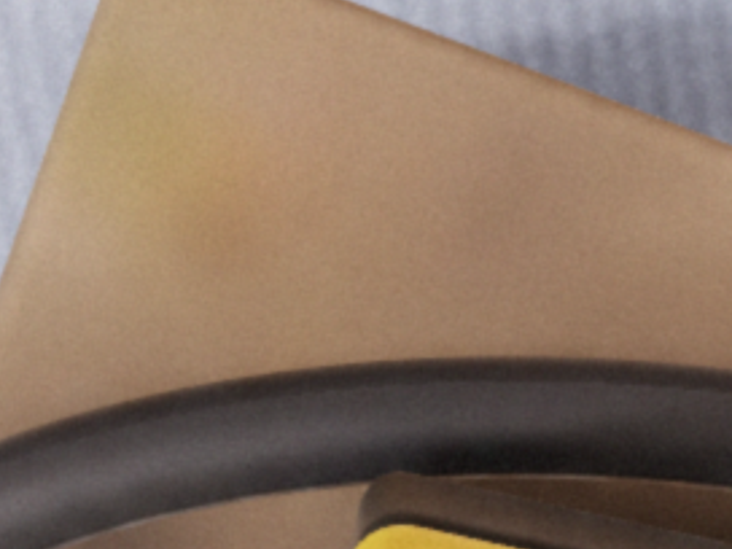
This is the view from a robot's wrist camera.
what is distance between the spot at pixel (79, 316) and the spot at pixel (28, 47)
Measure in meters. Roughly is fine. 0.59 meters
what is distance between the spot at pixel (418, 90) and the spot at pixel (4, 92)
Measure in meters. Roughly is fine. 0.60 meters
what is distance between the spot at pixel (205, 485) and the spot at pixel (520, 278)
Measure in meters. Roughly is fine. 0.05 meters
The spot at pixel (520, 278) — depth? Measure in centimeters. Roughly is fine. 23 centimeters
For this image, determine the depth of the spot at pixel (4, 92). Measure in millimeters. 805 millimeters
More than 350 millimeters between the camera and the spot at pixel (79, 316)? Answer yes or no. no
